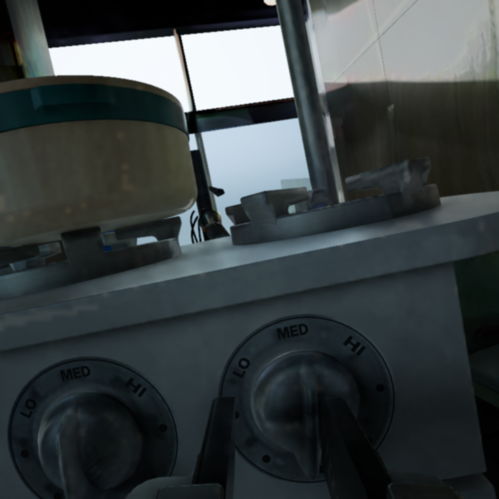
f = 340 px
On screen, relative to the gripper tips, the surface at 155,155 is higher.
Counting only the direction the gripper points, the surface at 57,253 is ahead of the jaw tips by 15.3 cm.
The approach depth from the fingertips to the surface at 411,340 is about 1.8 cm.
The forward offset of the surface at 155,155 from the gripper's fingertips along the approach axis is 7.3 cm.
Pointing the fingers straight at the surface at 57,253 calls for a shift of 14.7 cm to the left and 3.7 cm up.
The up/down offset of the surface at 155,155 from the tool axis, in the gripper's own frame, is 9.1 cm up.
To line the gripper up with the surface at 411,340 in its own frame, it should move 4.6 cm to the right and 2.0 cm up.
